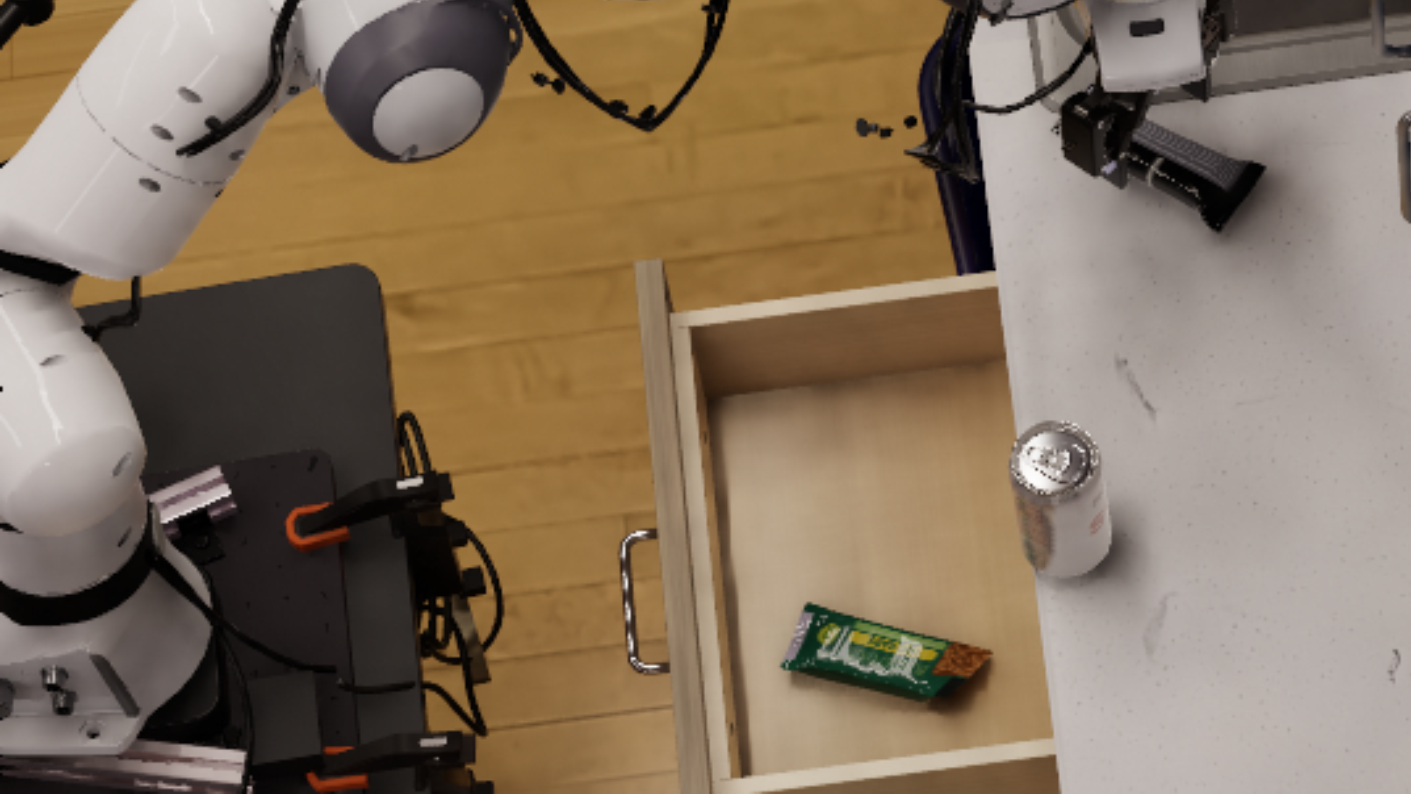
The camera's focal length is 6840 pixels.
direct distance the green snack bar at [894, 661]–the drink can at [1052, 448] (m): 0.3
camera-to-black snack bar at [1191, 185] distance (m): 4.4
